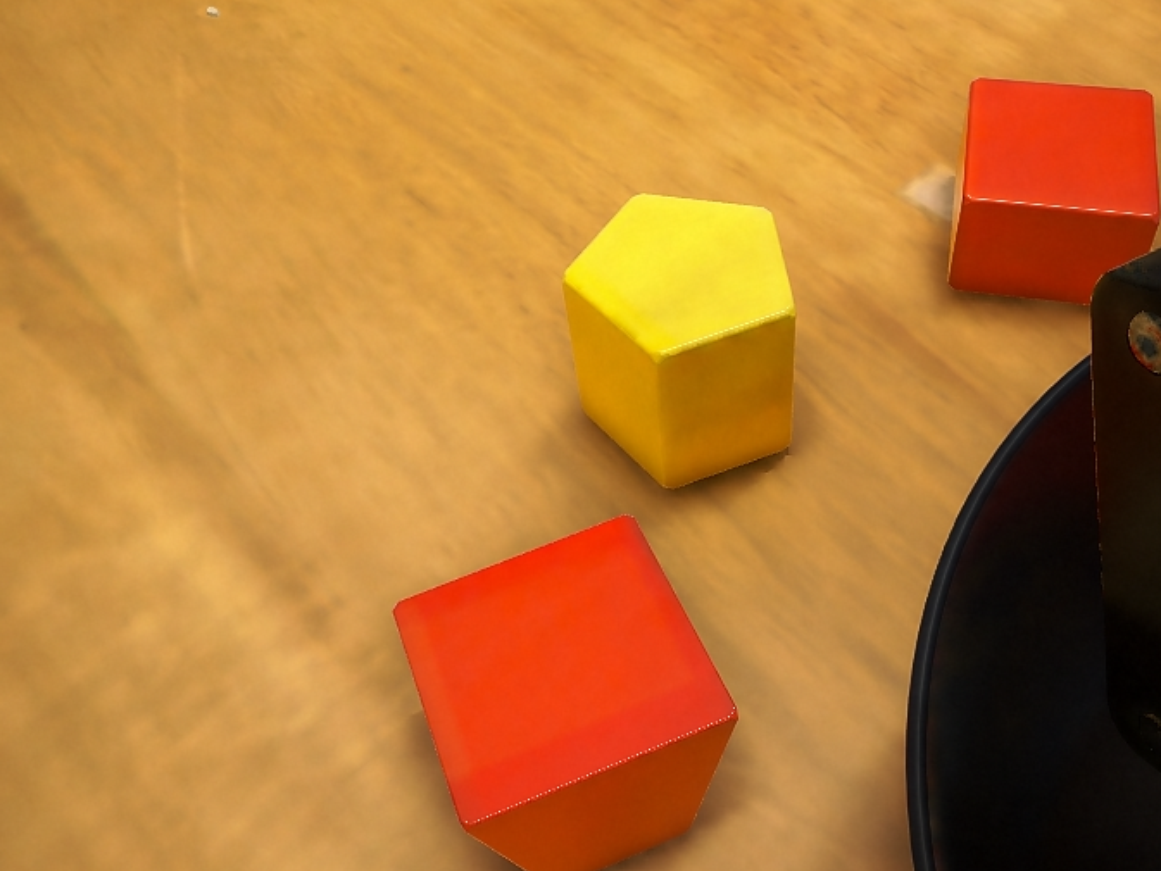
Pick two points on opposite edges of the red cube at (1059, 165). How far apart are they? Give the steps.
Real size ≈ 4.5 cm
Opposite edges: (1050, 299), (1066, 84)
Size in pixels = √((1066 − 1050)² + (299 − 84)²) = 216 px
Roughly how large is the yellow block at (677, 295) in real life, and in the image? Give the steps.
Real size ≈ 5.2 cm
Opposite edges: (662, 196), (707, 475)
Size in pixels = √((707 − 662)² + (475 − 196)²) = 283 px
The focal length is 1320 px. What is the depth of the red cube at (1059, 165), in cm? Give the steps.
Distance from the camera = focal length × real size / size in pixels = 1320 × 4.5 / 216 = 27.5 cm
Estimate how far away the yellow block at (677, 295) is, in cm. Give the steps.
Distance from the camera = focal length × real size / size in pixels = 1320 × 5.2 / 283 = 24.3 cm
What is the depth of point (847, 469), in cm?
25.0
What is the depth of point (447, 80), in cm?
32.4
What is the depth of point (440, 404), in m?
0.263
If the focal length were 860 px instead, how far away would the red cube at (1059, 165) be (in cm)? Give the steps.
Distance from the camera = focal length × real size / size in pixels = 860 × 4.5 / 216 = 17.9 cm
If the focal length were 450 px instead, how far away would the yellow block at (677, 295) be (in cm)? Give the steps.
Distance from the camera = focal length × real size / size in pixels = 450 × 5.2 / 283 = 8.3 cm
